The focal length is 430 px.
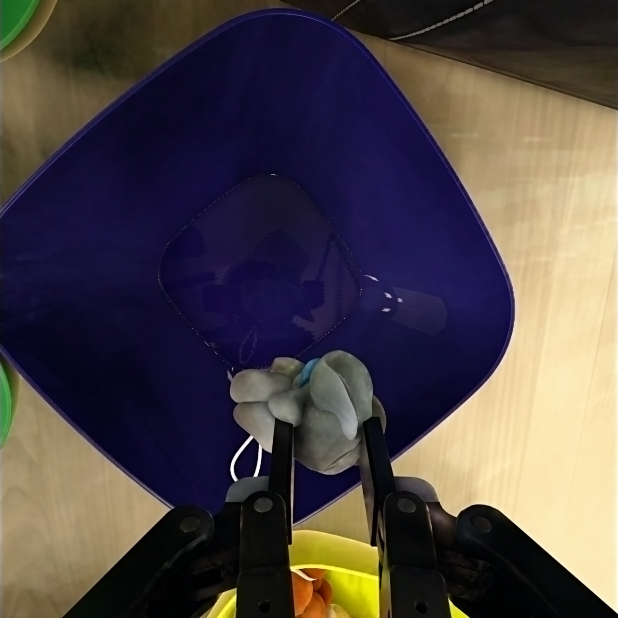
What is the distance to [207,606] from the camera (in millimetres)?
115

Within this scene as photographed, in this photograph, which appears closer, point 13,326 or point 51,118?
point 13,326

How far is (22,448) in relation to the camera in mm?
271

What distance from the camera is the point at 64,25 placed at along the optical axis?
0.723 feet

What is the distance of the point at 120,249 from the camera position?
23.0 centimetres

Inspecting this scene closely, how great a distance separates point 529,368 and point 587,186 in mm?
127

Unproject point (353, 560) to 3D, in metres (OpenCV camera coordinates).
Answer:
(0.024, 0.138, 0.235)

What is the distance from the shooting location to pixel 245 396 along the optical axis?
0.532 ft

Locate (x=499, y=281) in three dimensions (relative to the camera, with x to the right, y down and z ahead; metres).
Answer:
(0.089, -0.013, 0.201)

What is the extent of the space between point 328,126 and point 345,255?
0.255ft

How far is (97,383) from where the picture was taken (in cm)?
20.8

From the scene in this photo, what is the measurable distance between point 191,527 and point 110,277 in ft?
0.53

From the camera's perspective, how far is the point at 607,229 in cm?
28.8

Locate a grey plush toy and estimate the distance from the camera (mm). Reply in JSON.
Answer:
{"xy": [319, 412], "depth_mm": 153}

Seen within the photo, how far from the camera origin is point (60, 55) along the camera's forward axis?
0.733ft

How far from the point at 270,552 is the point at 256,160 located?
7.71 inches

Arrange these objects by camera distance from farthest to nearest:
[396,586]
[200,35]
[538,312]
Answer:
[538,312] → [200,35] → [396,586]

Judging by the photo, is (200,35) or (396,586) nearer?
(396,586)
